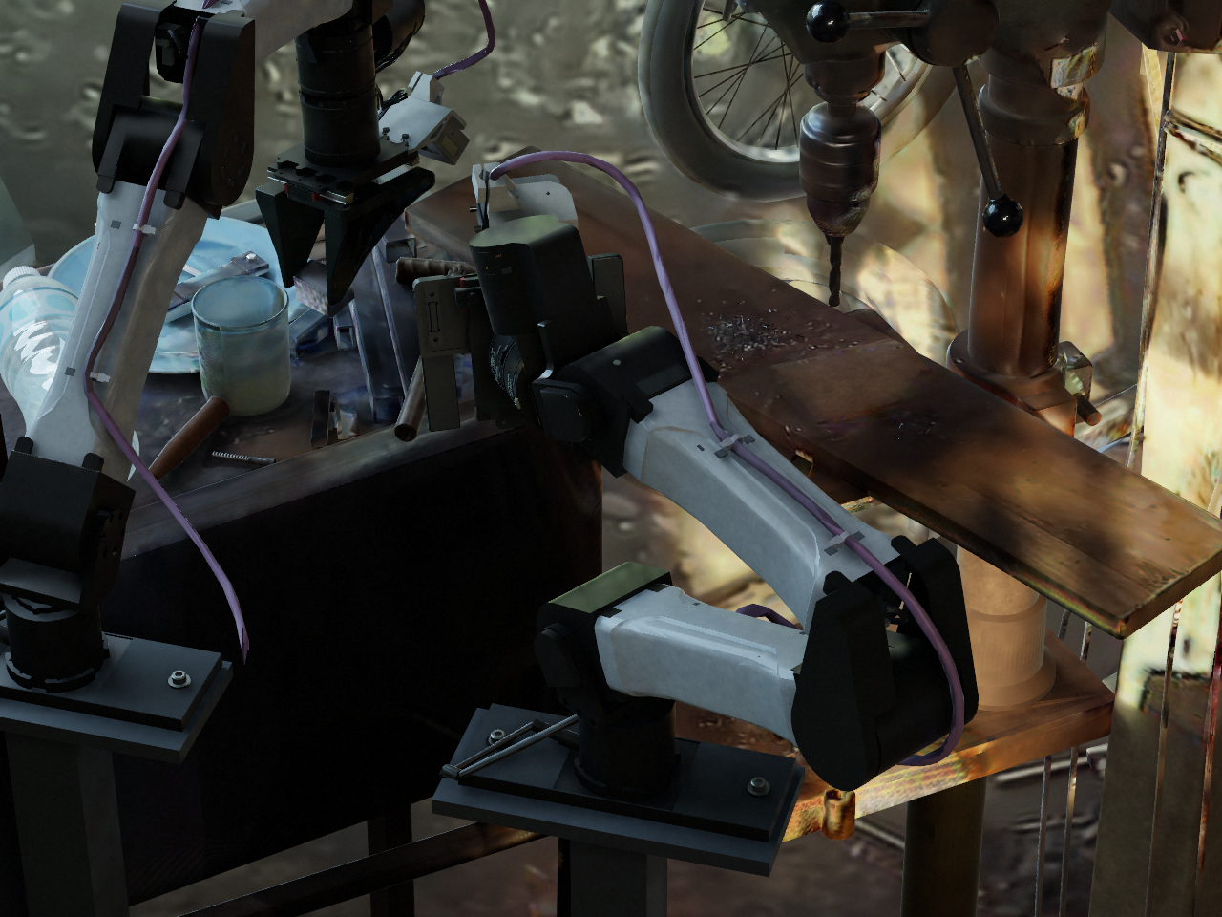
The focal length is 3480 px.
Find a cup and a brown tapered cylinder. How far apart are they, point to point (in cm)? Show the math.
Cup: pixel (258, 354), depth ≈ 257.9 cm
Brown tapered cylinder: pixel (191, 439), depth ≈ 256.4 cm
Gap in the image plane ≈ 7.9 cm
Depth gap = 257.9 − 256.4 = 1.5 cm
Distance = √(gap in the image plane² + depth gap²) = √(7.9² + 1.5²) = 8.0 cm
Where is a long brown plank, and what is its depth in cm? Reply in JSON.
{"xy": [979, 475], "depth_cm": 230.6}
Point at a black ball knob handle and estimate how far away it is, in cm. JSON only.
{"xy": [939, 32], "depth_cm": 213.2}
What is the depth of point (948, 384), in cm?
238.8
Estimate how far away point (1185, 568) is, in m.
2.231
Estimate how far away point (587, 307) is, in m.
2.112
